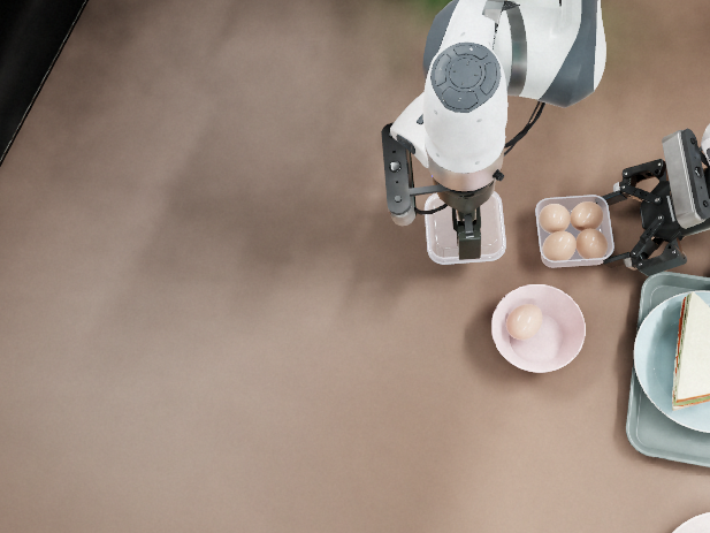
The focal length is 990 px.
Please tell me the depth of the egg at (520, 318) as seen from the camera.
approximately 1.28 m
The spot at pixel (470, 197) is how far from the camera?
approximately 1.15 m
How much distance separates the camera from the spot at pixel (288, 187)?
approximately 1.44 m
